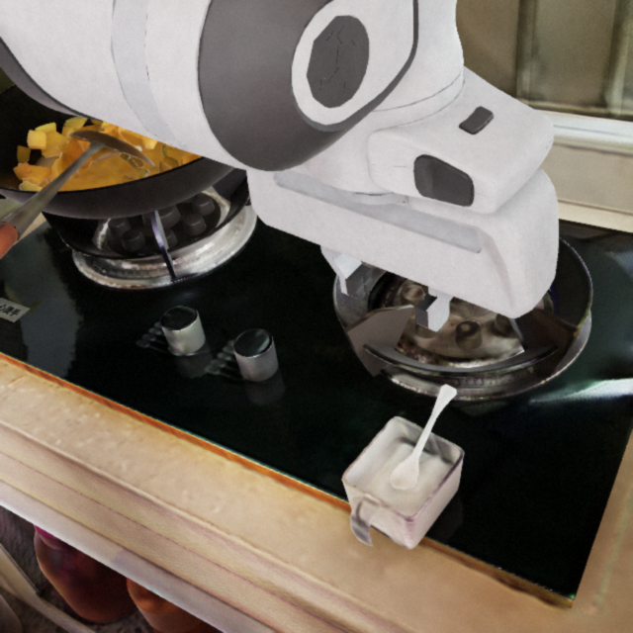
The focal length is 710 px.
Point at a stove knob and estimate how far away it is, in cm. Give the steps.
Location: (191, 334)
Edges: (175, 306), (190, 353)
Size in the image = sqrt((190 - 175)**2 + (353 - 306)**2) = 49 px
True size ~ 4.9 cm
Distance = focal length * true size / size in the image = 710 * 4.9 / 49 = 71.0 cm
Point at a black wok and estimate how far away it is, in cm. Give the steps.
Location: (153, 198)
Edges: (53, 214), (230, 171)
Size in the image = sqrt((230 - 53)**2 + (214 - 171)**2) = 182 px
True size ~ 18.1 cm
Distance = focal length * true size / size in the image = 710 * 18.1 / 182 = 70.6 cm
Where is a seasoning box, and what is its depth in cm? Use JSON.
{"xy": [444, 465], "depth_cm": 55.0}
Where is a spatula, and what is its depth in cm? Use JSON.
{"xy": [100, 140], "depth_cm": 74.5}
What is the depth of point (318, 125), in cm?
26.1
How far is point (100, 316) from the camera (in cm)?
78.2
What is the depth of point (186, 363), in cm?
71.0
